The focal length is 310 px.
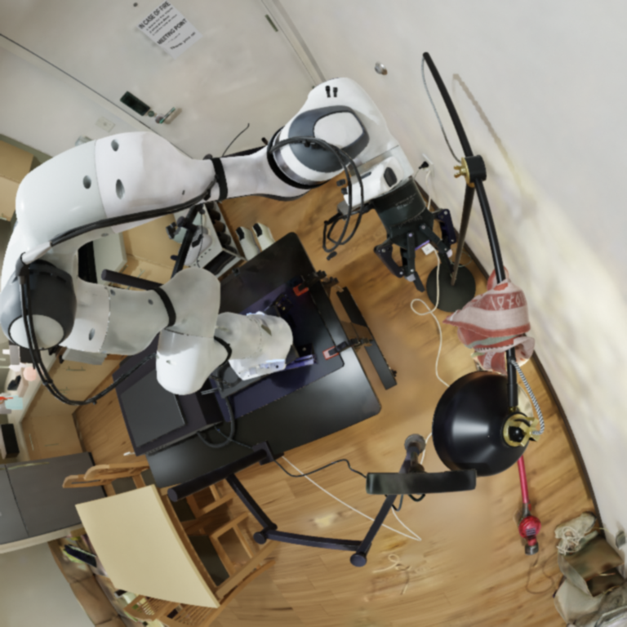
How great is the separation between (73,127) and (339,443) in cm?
234.0

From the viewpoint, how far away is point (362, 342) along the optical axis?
2.856 feet

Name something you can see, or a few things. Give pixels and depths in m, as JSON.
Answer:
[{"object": "stick vacuum", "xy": [524, 520], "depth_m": 1.050}, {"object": "red striped cloth", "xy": [491, 322], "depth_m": 0.402}, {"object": "black lamp stand", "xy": [491, 417], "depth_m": 0.415}, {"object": "cloth bag", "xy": [573, 535], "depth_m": 0.942}]

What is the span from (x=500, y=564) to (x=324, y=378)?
1.753 metres

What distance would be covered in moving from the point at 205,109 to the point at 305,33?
0.732m

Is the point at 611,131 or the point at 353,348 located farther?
the point at 353,348

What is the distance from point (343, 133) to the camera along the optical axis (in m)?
0.325

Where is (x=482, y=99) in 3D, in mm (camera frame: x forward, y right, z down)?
(536, 405, -515)

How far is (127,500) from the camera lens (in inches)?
50.90

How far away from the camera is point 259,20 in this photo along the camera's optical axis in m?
1.077

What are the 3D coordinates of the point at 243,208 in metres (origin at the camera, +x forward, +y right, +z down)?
(2.140, -0.514, -0.772)

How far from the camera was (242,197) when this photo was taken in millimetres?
2158

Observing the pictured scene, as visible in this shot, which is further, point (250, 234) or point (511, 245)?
point (250, 234)

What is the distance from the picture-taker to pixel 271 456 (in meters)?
0.878

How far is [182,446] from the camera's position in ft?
3.417

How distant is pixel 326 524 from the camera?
1.627 meters

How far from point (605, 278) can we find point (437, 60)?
68.0 centimetres

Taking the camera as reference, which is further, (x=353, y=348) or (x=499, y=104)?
(x=353, y=348)
